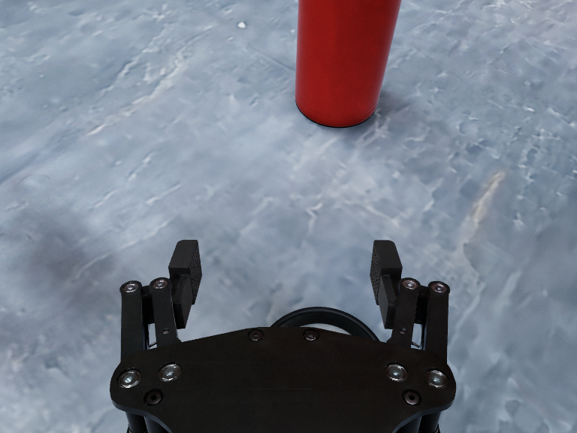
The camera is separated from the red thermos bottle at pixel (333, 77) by 305 mm.
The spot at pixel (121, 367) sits 121 mm from the camera.
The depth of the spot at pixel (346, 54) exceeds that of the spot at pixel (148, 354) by 164 mm.
